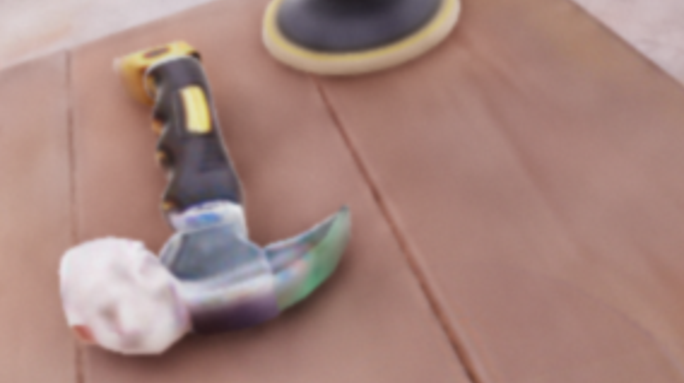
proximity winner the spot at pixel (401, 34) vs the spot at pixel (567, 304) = The spot at pixel (567, 304)
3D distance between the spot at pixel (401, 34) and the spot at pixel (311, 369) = 17.6 cm
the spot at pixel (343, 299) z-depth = 21.0 cm
